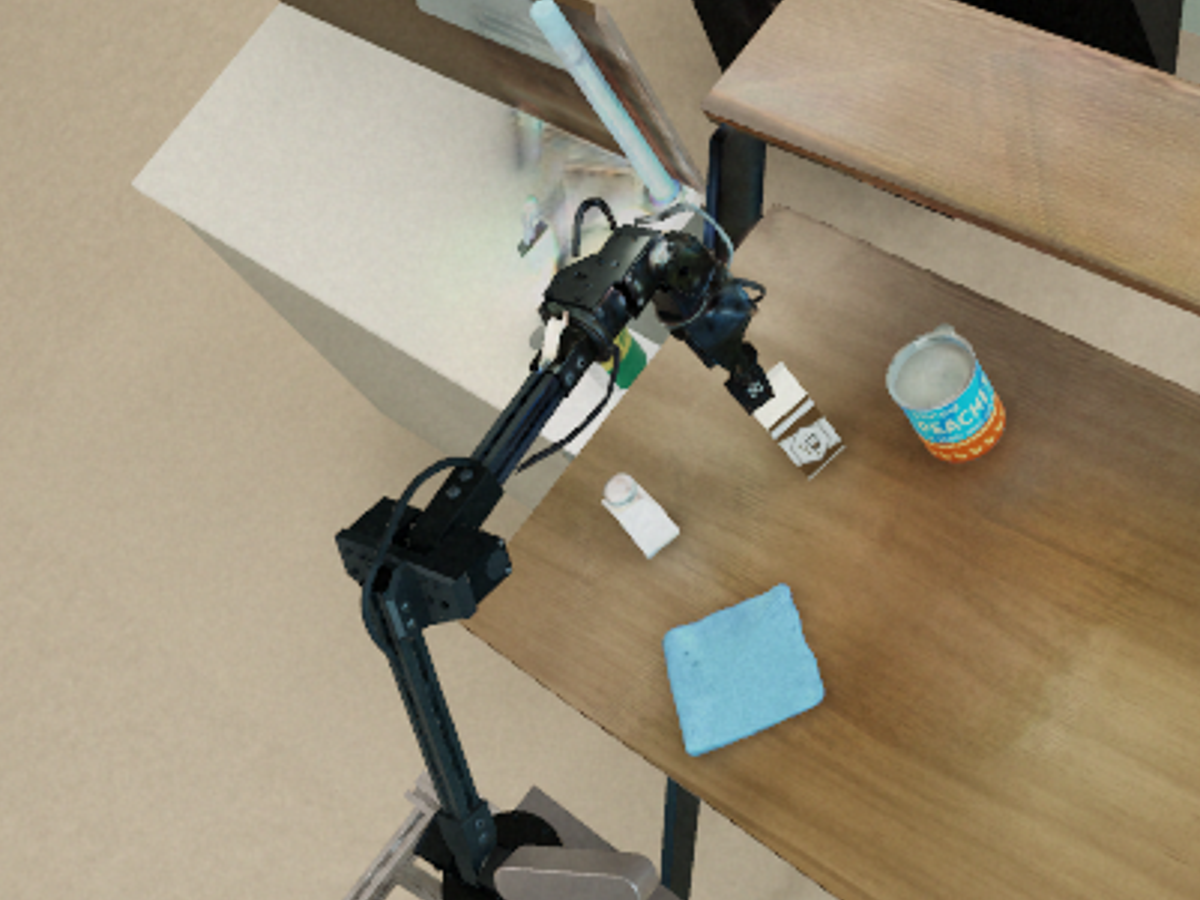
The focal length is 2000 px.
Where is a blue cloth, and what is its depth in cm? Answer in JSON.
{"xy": [737, 683], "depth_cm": 149.3}
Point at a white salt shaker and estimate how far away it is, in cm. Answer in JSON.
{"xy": [653, 521], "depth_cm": 157.0}
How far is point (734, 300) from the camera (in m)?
1.38
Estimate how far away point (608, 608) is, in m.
1.59
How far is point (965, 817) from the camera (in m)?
1.37
